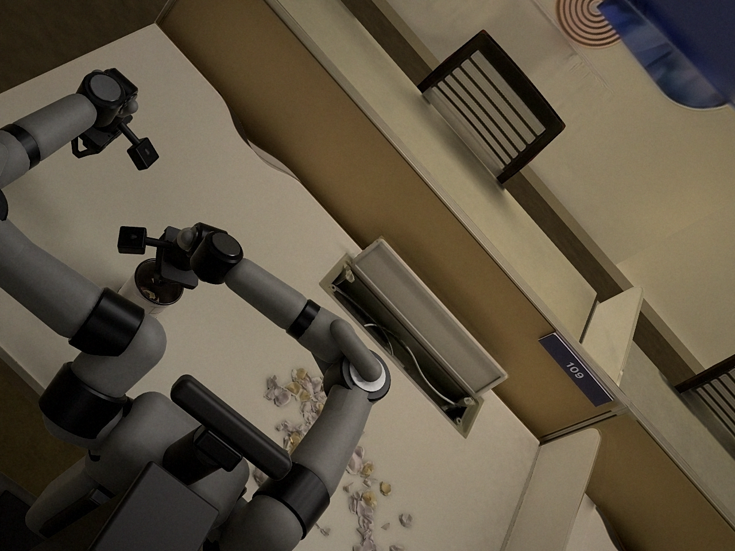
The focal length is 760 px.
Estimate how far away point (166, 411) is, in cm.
103.5
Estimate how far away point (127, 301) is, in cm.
100.1
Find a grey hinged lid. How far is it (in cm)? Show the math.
Pixel: (417, 316)
Endpoints: (365, 248), (493, 387)
Apparent span = sqrt((493 - 365)^2 + (387 - 248)^2) = 189 px
Physical span: about 46.1 cm
Depth = focal length * physical span / apparent span = 760 * 46.1 / 189 = 185.4 cm
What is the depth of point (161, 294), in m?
1.428
